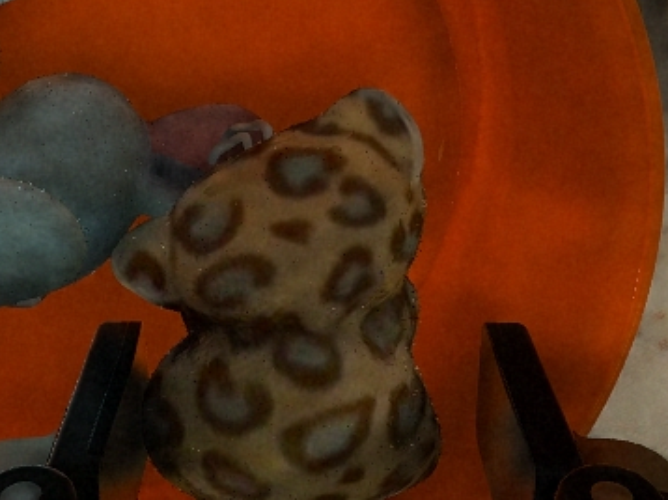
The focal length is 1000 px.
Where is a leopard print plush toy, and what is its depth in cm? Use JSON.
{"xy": [278, 301], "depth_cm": 13.2}
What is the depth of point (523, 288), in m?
0.162
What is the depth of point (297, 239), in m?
0.132
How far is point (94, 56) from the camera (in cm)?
15.8
